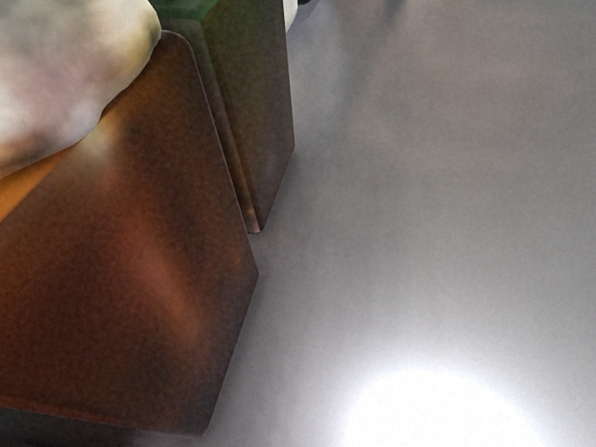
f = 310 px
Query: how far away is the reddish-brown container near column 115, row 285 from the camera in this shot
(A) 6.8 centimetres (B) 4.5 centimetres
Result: A
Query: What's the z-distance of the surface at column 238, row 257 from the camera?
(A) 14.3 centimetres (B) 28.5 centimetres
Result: A
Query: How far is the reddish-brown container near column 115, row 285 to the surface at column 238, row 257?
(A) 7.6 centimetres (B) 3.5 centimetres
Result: A
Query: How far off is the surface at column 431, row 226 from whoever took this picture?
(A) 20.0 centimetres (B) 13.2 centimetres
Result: A
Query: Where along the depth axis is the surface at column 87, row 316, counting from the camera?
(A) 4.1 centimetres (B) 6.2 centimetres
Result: B
